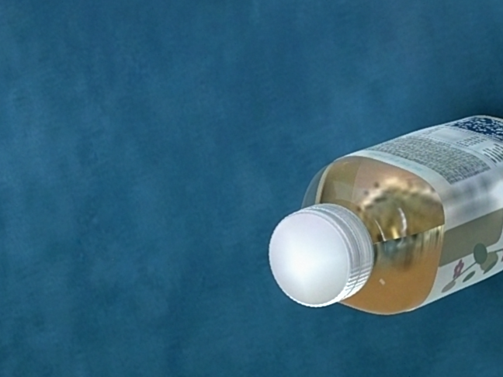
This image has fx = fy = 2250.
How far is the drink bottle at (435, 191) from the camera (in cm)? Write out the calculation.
True span ~ 7.2 cm
Opposite edges: (411, 132), (472, 283)
Span in pixels = sqrt((472 - 411)**2 + (283 - 132)**2) = 163 px
Distance = focal length * true span / span in pixels = 2250 * 7.2 / 163 = 99.4 cm
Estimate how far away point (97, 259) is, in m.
1.190
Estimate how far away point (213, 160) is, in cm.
114.1
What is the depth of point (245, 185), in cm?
113.2
